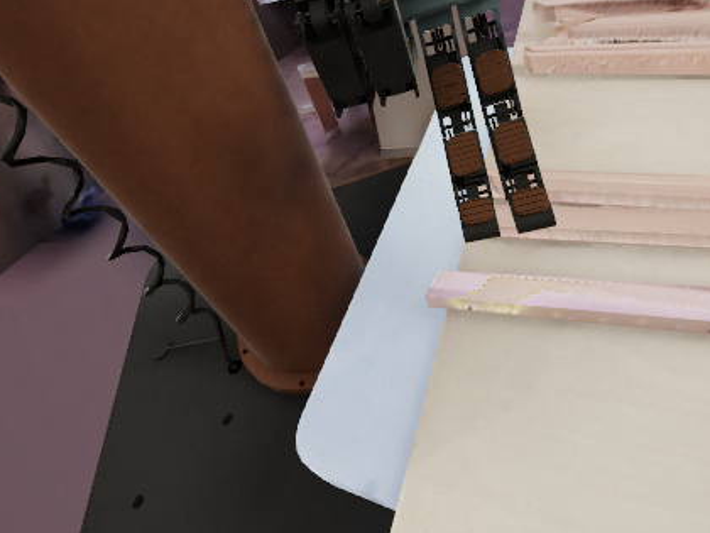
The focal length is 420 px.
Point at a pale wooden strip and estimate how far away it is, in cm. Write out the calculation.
Pixel: (661, 312)
Opposite edges: (657, 329), (662, 284)
Apparent size = √((662 - 657)² + (329 - 284)²) = 45 px
Physical size ≈ 2.5 cm
Distance = focal length × physical size / apparent size = 420 × 2.5 / 45 = 23.3 cm
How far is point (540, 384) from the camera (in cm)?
23.1
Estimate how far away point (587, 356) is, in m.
0.234
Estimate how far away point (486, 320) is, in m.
0.266
